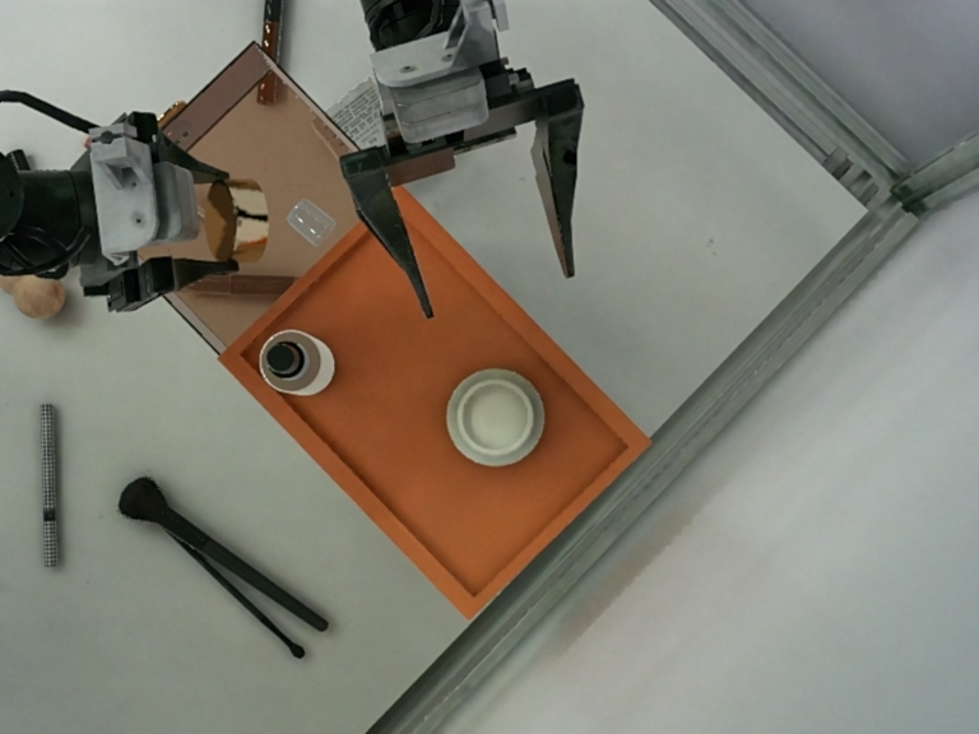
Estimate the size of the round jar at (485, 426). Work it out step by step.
Actual span ≈ 6.0 cm
Edge pixels: (461, 451), (530, 382)
Apparent span = √((530 - 461)² + (451 - 382)²) = 98 px
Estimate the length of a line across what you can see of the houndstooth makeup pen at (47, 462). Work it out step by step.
Actual span ≈ 8.4 cm
Edge pixels: (46, 404), (49, 509)
Apparent span = √((49 - 46)² + (509 - 404)²) = 105 px
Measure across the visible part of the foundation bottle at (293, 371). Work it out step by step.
Actual span ≈ 3.7 cm
Edge pixels: (287, 392), (306, 334)
Apparent span = √((306 - 287)² + (392 - 334)²) = 61 px
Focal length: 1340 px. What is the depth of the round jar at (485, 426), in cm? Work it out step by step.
Depth = focal length × actual span / apparent span = 1340 × 6.0 / 98 = 82.0 cm
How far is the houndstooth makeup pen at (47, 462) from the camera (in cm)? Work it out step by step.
Depth = focal length × actual span / apparent span = 1340 × 8.4 / 105 = 107.2 cm
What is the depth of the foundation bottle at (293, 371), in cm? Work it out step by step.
Depth = focal length × actual span / apparent span = 1340 × 3.7 / 61 = 81.3 cm
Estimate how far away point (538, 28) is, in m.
1.088
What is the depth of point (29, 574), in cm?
107.2
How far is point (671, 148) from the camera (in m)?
1.083
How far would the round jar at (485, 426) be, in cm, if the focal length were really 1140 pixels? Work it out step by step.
Depth = focal length × actual span / apparent span = 1140 × 6.0 / 98 = 69.8 cm
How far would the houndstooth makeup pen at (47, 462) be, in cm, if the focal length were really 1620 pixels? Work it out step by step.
Depth = focal length × actual span / apparent span = 1620 × 8.4 / 105 = 129.6 cm
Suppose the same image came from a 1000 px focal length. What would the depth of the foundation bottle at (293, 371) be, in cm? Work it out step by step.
Depth = focal length × actual span / apparent span = 1000 × 3.7 / 61 = 60.7 cm
